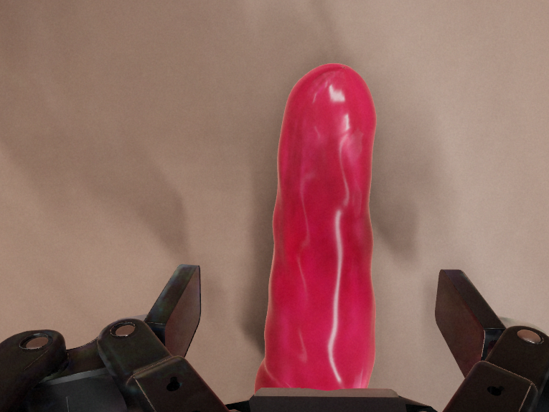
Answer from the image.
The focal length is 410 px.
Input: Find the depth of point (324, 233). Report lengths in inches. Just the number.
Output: 4.9
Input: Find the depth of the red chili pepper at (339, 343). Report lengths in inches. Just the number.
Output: 5.3
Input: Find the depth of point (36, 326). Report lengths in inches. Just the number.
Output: 7.4
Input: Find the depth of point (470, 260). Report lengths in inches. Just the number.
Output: 6.5
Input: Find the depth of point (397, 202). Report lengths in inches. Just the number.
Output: 6.2
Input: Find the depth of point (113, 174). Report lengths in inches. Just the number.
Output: 6.4
